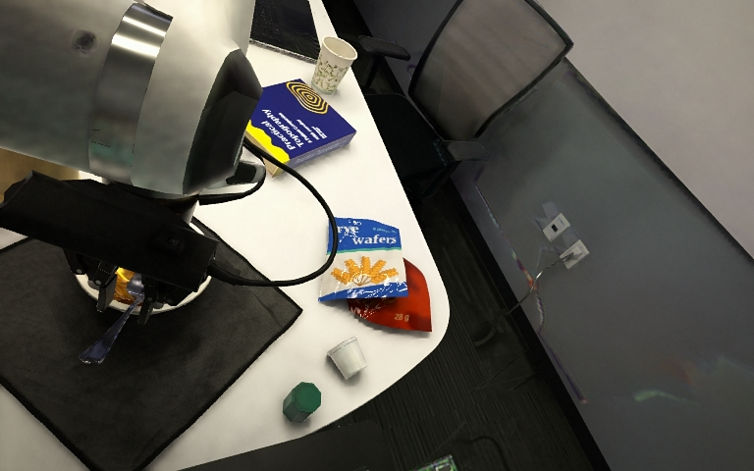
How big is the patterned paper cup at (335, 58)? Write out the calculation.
Actual size ≈ 13.4 cm
Opposite edges: (327, 94), (341, 39)
Apparent size = √((341 - 327)² + (94 - 39)²) = 57 px
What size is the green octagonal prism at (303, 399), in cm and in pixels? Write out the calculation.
Actual size ≈ 5.1 cm
Opposite edges: (286, 417), (316, 387)
Apparent size = √((316 - 286)² + (417 - 387)²) = 42 px
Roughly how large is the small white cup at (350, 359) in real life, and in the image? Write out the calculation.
Actual size ≈ 4.7 cm
Opposite edges: (340, 342), (358, 372)
Apparent size = √((358 - 340)² + (372 - 342)²) = 35 px
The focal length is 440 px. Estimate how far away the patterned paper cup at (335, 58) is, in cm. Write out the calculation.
Depth = focal length × actual size / apparent size = 440 × 13.4 / 57 = 103.4 cm
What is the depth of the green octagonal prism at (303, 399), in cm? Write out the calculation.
Depth = focal length × actual size / apparent size = 440 × 5.1 / 42 = 53.4 cm
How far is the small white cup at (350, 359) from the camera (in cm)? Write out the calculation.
Depth = focal length × actual size / apparent size = 440 × 4.7 / 35 = 59.1 cm
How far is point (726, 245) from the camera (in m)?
1.347
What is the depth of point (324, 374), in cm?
61.7
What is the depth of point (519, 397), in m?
1.737
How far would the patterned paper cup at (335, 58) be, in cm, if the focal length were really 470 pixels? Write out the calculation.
Depth = focal length × actual size / apparent size = 470 × 13.4 / 57 = 110.5 cm
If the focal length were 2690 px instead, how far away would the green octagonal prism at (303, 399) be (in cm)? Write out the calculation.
Depth = focal length × actual size / apparent size = 2690 × 5.1 / 42 = 326.6 cm
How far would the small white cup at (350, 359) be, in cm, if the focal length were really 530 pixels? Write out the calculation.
Depth = focal length × actual size / apparent size = 530 × 4.7 / 35 = 71.2 cm
